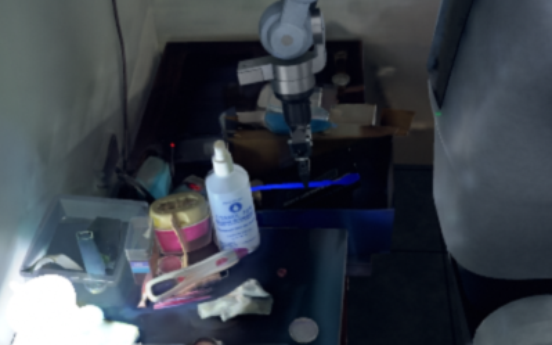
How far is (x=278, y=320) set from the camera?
1170mm

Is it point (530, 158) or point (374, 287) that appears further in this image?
point (374, 287)

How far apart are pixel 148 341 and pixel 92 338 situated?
8.6 cm

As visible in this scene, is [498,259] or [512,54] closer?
[512,54]

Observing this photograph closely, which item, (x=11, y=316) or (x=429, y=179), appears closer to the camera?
(x=11, y=316)

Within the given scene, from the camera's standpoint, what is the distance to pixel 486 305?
85.2cm

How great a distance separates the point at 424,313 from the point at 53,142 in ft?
3.38

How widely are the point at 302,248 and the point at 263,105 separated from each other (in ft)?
1.79

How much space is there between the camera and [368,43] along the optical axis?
198.8cm

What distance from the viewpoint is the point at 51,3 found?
1.28 m

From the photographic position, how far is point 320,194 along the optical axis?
143.6 centimetres

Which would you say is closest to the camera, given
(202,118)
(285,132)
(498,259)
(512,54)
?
(512,54)

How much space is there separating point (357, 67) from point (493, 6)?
1.31 meters

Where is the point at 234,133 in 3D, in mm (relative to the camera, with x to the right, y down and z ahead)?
(-85, -80, 1533)

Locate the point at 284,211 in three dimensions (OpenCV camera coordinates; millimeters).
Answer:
(15, 70, 1368)

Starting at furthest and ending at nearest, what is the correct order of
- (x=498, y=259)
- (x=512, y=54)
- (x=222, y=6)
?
(x=222, y=6), (x=498, y=259), (x=512, y=54)

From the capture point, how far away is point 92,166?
1516 millimetres

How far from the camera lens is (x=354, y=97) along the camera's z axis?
1.79 m

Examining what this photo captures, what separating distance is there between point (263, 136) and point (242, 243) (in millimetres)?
347

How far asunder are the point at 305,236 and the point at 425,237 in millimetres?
845

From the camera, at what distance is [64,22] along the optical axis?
4.398ft

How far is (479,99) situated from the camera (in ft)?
2.04

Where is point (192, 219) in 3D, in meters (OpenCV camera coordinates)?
(-0.136, 0.077, 1.226)
